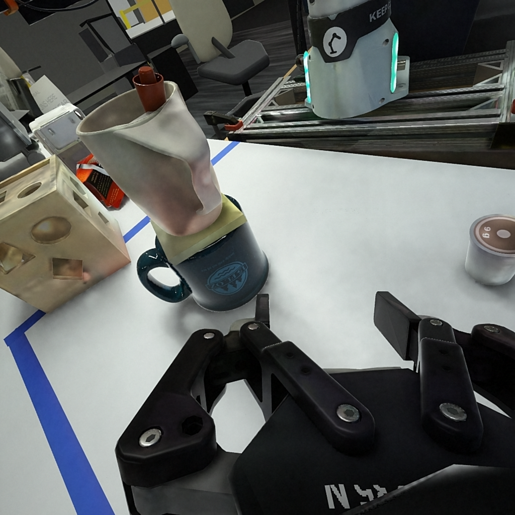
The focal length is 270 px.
Q1. What's the horizontal offset of the dark teal mug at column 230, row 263 from the tool tip in this view?
A1. About 6.7 cm to the left, I think.

Q2. Along the line the hand is pointing, how far ahead of the fingertips does the beige pitcher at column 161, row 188 lie?
A2. Approximately 5.2 cm.

Q3. How would you describe where pixel column 24, row 365 is, relative to the fingers, on all three gripper axes?
A3. That's 34.3 cm to the left, 15.5 cm down and 13.8 cm forward.

